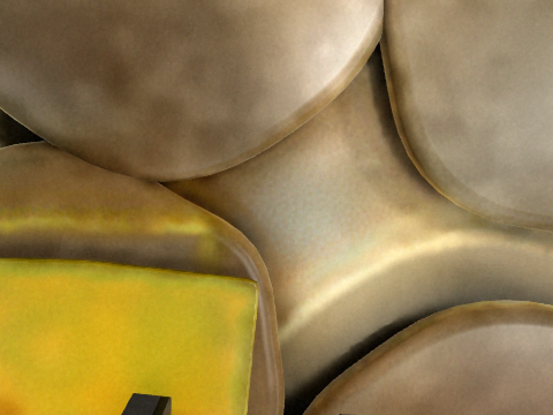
> i need the depth for the point at (536, 57)
0.180 m
> Guess how far the point at (277, 98) is from the lens.
0.182 m
> Between the point at (194, 88) and the point at (536, 57), what's the distance?
0.073 m
> What's the distance from my viewpoint to the point at (392, 401)?
0.191 m
> What is the depth value of the point at (194, 88)?
0.180 m
> What's the range from the camera to the point at (19, 73)?
0.179 m
> Estimate depth: the point at (68, 21).
0.177 m
